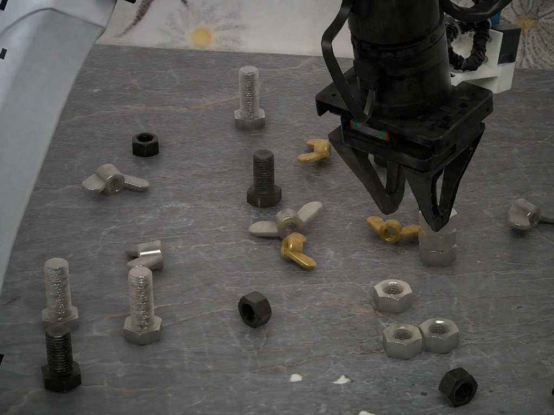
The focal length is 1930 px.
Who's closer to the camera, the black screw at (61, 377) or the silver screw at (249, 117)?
the black screw

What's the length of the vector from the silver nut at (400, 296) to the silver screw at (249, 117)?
0.3 metres

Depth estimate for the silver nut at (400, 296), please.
1.3 metres

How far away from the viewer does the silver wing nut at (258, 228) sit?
1.4 metres

